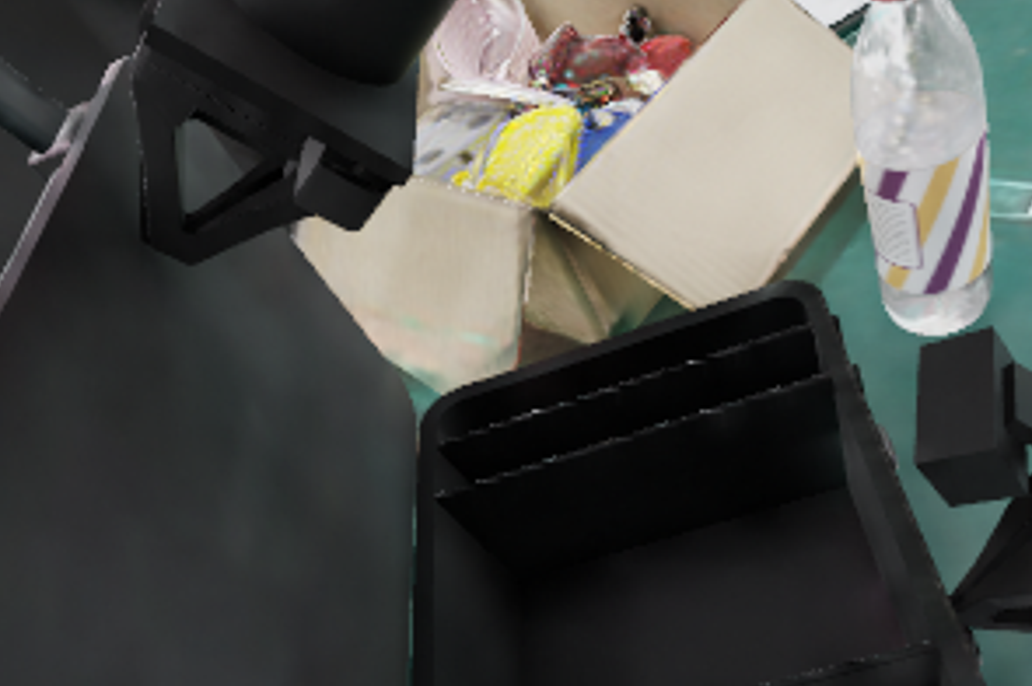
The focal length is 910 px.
[INFO] object width the red capped water bottle near (x=918, y=68) (inches): 2.3
[INFO] sensor-to-red capped water bottle near (x=918, y=68) distance (inches): 15.9
[INFO] the black plastic case distance to camera (inches): 18.6
[INFO] the red capped water bottle near (x=918, y=68) / the black plastic case near (x=617, y=610) distance (inches): 11.7
